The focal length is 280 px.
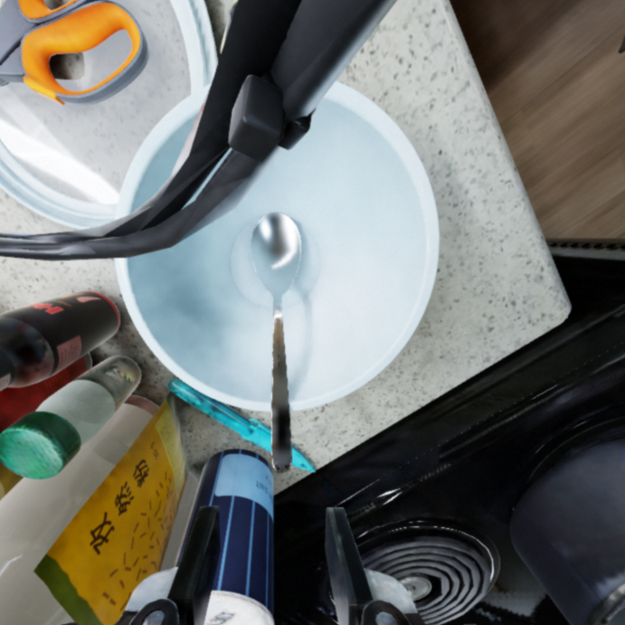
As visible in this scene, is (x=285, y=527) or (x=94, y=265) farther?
(x=285, y=527)

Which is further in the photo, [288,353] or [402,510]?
[402,510]

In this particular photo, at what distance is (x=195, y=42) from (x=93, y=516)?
30.0 cm

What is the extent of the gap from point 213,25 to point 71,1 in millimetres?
81

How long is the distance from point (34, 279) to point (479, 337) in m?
0.407

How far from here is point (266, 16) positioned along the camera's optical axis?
0.024 metres

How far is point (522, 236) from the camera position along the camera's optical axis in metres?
0.270

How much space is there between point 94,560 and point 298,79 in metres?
0.228

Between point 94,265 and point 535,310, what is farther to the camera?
point 535,310

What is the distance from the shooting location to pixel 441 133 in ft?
0.791

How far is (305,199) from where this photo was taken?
0.720ft

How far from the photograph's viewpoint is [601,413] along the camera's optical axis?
26.7 centimetres

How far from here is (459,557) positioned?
288 mm

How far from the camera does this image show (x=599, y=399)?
0.268 metres

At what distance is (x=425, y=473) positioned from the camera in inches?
10.03

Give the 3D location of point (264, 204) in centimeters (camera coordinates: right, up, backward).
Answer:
(-4.1, 7.5, -22.1)

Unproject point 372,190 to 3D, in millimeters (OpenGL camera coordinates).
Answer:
(32, 69, -194)
